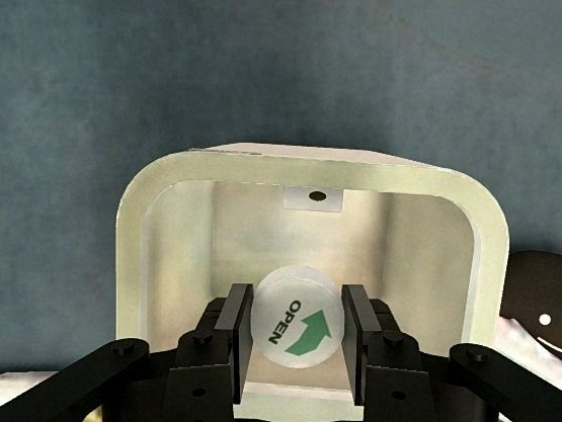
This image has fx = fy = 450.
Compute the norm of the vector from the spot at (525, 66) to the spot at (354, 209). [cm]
Around 14.7 cm, point to point.
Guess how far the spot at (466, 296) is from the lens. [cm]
Estimated at 18.8 cm.
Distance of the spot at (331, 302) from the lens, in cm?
Roughly 14.7 cm from the viewpoint.
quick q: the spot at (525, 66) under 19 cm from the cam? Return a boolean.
False
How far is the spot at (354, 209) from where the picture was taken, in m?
The camera is 0.319 m from the spot at (354, 209).
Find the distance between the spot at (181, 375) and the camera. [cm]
Approximately 8.9 cm.
